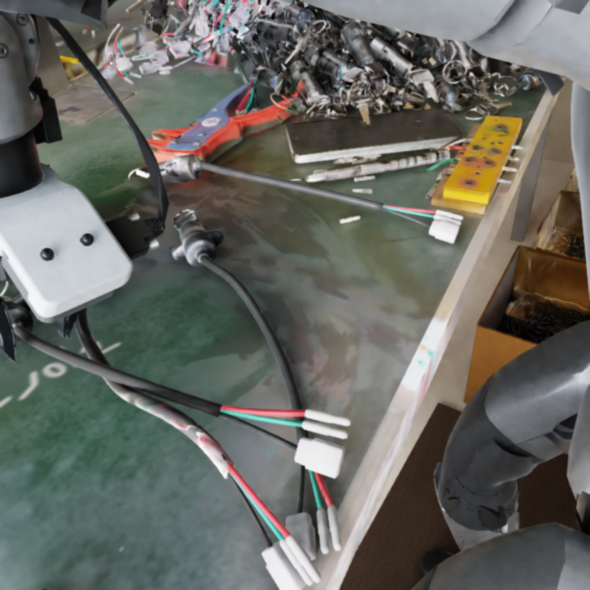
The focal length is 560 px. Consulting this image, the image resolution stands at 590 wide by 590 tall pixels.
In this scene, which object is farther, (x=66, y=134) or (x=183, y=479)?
(x=66, y=134)

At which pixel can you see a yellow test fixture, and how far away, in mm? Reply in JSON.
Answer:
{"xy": [488, 141], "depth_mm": 522}

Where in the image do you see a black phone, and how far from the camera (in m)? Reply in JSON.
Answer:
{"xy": [409, 134], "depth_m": 0.570}

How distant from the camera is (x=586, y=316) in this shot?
132.5 cm

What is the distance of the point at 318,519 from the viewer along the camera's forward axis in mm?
265

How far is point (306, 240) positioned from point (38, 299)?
25.4cm

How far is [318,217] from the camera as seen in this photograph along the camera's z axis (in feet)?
1.596

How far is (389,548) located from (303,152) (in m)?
0.830

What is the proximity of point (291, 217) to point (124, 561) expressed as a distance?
305 mm

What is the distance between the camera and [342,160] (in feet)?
1.814

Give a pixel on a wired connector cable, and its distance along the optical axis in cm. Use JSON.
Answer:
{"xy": [330, 459], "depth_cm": 25.5}

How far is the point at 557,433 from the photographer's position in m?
0.581

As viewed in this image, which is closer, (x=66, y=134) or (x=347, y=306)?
(x=347, y=306)

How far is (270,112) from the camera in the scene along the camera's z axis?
0.621 m

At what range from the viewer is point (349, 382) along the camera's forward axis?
34.3cm

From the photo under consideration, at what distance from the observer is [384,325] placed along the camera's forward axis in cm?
37.8

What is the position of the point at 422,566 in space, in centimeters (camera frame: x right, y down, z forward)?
(23.2, 49.5, 102.4)

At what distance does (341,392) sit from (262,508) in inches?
4.23

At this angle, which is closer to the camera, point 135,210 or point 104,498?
point 104,498

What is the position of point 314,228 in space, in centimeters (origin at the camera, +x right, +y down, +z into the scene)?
(1.6, -5.6, 47.3)
